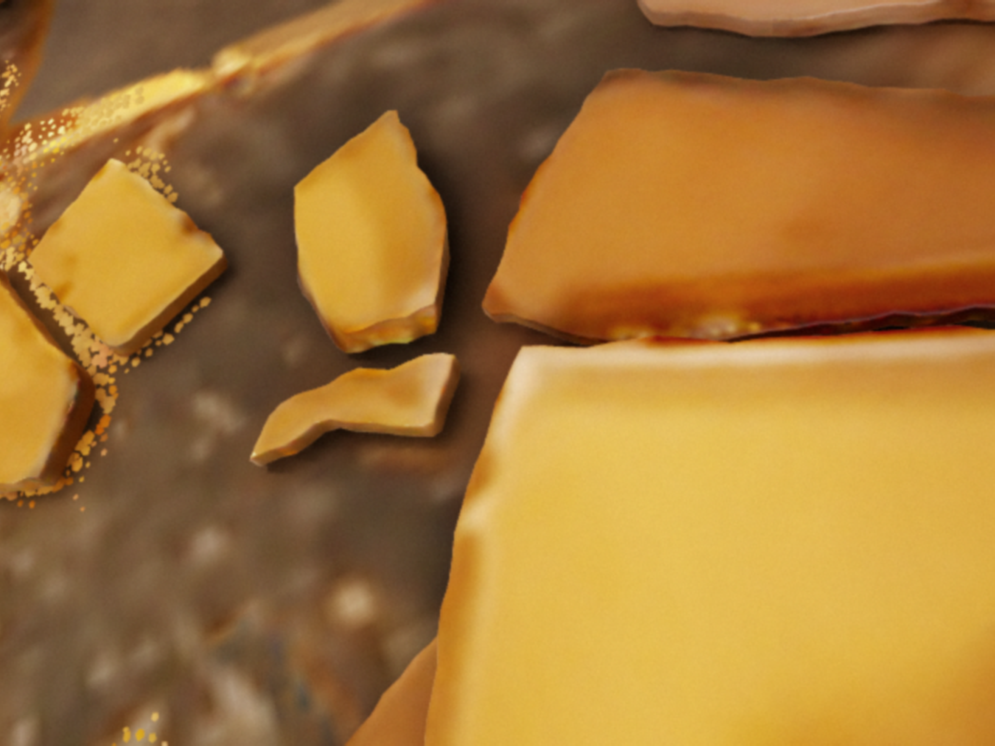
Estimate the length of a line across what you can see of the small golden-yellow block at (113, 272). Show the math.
Actual size ~ 2.6 cm
Edge pixels: (74, 316), (174, 206)
Size in the image = sqrt((174 - 74)**2 + (316 - 206)**2) = 149 px
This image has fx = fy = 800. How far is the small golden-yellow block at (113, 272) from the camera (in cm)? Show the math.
Depth = focal length * actual size / size in the image = 800 * 2.6 / 149 = 14.0 cm
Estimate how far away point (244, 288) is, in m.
0.131
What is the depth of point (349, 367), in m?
0.117
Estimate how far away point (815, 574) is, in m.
0.068
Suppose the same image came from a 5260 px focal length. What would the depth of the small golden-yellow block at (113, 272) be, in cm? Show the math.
Depth = focal length * actual size / size in the image = 5260 * 2.6 / 149 = 91.8 cm
